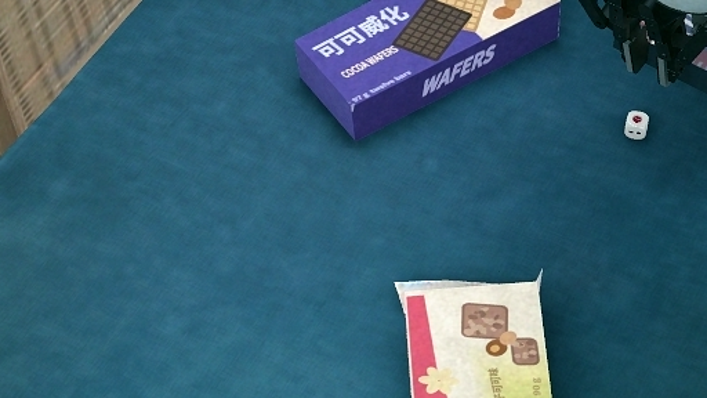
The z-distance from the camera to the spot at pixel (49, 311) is 1.25 metres.
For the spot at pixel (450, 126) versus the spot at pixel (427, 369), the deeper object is the spot at pixel (450, 126).
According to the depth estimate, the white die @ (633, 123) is 1.30 metres from the camera.
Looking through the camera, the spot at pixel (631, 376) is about 1.17 metres away.
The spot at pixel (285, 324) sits 1.23 metres from the camera.
